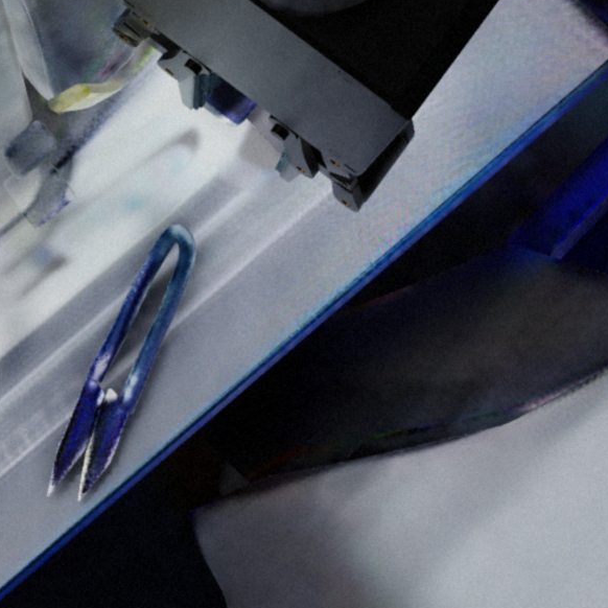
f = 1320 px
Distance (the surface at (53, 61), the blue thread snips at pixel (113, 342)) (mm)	124
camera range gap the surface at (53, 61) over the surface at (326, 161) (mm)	79
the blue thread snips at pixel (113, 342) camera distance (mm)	564
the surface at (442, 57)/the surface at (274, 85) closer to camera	surface at (442, 57)
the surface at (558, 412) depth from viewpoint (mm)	701
